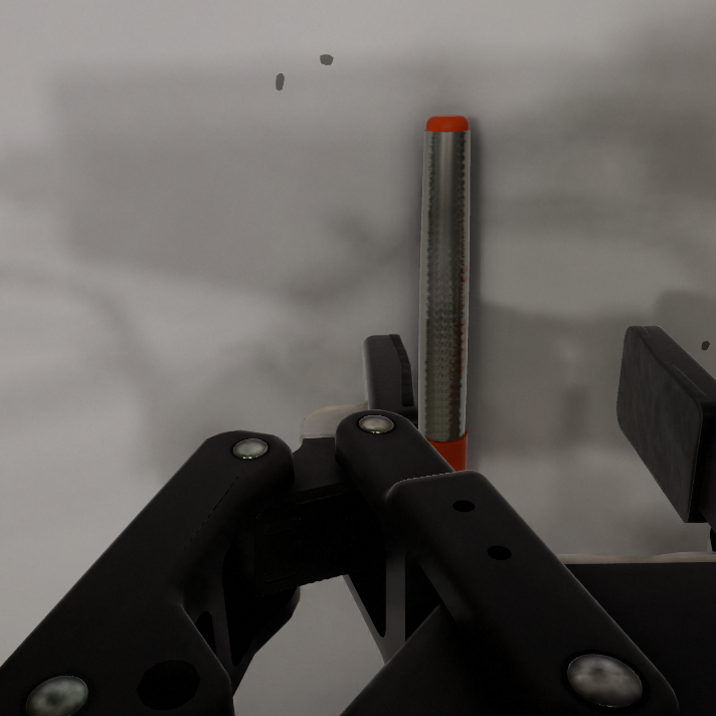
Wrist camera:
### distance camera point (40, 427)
8.5 in

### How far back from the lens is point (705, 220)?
8.0 in

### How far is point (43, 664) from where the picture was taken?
3.2 in

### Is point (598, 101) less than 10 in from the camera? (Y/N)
Y

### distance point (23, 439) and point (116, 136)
3.3 in

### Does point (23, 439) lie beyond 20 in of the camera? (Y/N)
N

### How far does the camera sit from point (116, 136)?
7.4 in

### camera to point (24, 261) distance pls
7.8 in

